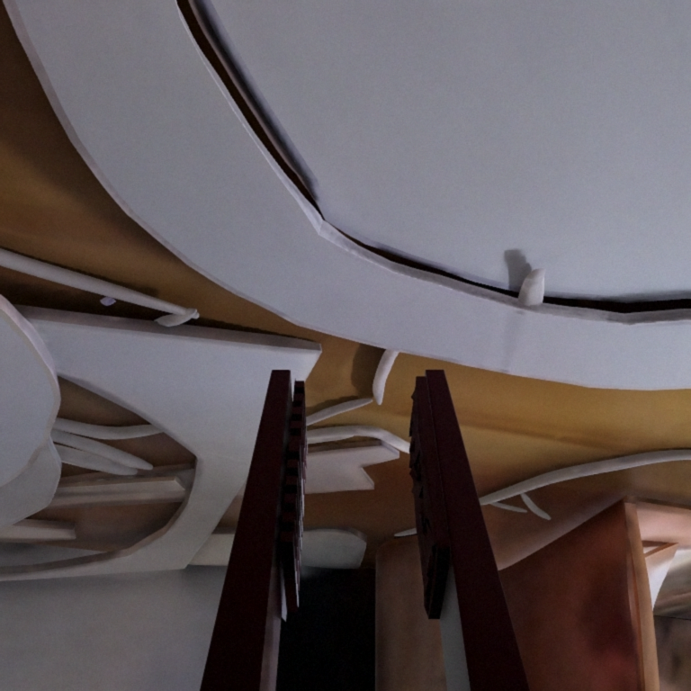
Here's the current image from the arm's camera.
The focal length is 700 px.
The distance of the white disc @ (272, 250) from the white sheet @ (139, 356) is about 3 inches.
The distance of the long thin strip @ (101, 288) from the thin white shaving @ (373, 431) is about 5 inches.
The distance of the small white scrap @ (533, 299) from the spot at (507, 544) is about 10 inches.
The distance of the spot at (538, 121) from the spot at (160, 99) is about 3 inches.
The distance of the spot at (412, 390) from the spot at (320, 252) is about 4 inches.
The depth offset of the thin white shaving @ (373, 431) relative to the small white scrap @ (533, 299) is 3 inches.
Between the white sheet @ (139, 356) and the white disc @ (272, 250), the lens is nearest to the white disc.
